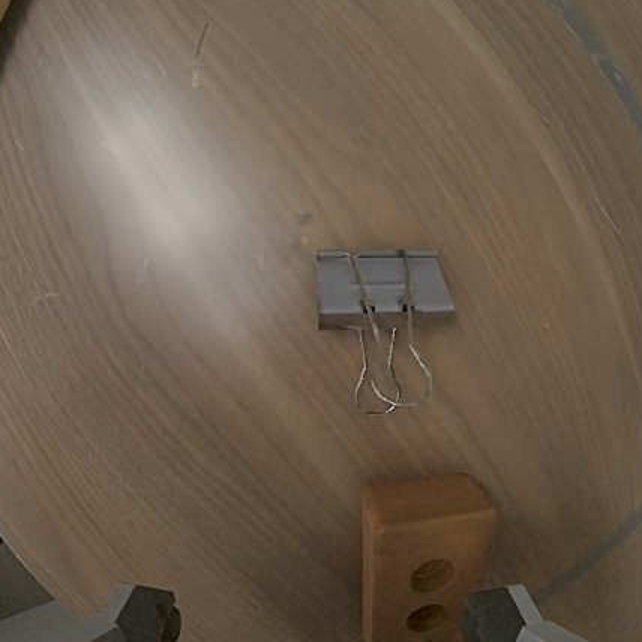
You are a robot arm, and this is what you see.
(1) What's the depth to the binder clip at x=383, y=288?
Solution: 0.154 m.
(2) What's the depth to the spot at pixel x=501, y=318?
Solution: 0.176 m.
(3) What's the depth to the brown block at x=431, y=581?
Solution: 0.154 m.
